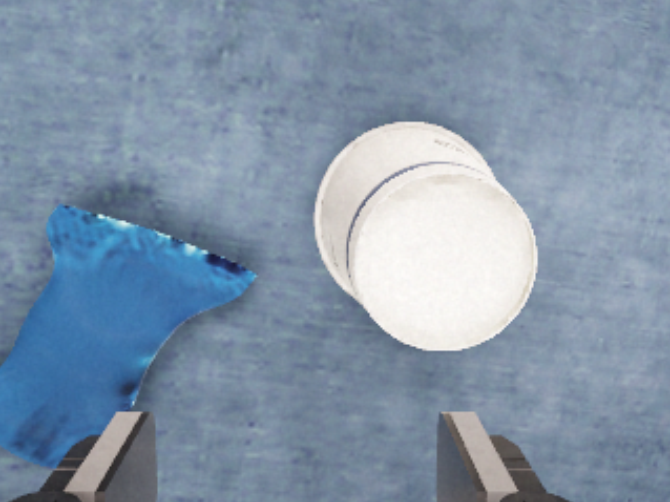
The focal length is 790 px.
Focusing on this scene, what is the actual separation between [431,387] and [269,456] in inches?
2.87

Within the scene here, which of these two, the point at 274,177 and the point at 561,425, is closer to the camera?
the point at 274,177

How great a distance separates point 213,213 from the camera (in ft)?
1.01

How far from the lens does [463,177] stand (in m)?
0.23

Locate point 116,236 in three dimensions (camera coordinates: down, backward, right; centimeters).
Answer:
(-0.5, -28.6, -7.9)

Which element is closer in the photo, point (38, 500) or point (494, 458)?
point (38, 500)

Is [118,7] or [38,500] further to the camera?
[118,7]

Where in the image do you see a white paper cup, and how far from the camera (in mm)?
[377,196], 230 mm

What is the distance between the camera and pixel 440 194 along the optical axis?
0.23 metres

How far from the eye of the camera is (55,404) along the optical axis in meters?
0.31

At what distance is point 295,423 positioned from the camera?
327 mm

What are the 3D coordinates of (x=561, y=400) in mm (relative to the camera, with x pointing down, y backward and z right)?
(61, -328, 93)

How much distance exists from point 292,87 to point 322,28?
2.4cm

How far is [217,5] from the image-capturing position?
295 millimetres

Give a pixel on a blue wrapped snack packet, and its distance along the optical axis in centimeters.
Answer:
(112, 301), 29.1 centimeters

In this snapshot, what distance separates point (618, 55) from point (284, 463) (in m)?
0.21

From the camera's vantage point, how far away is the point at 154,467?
16.2 centimetres

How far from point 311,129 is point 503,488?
20.0 cm

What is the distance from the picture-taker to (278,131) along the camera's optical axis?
11.98 inches
